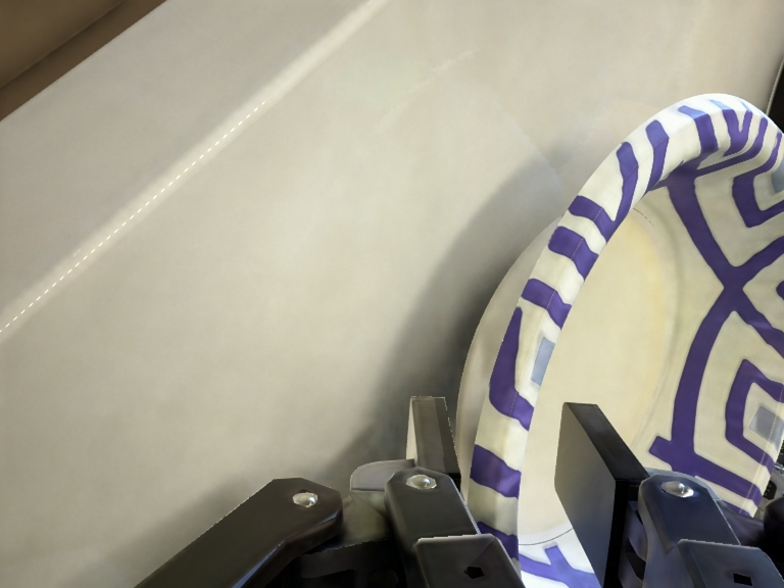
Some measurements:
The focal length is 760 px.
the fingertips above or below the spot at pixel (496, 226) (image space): below
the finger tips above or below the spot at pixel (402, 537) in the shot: above
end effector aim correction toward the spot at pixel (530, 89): right by 0.01 meters; up by 0.08 meters
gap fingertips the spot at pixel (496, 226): 0.05 meters
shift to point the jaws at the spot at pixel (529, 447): right by 0.02 meters; down by 0.02 meters
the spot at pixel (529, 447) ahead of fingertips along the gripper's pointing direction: 0.04 meters
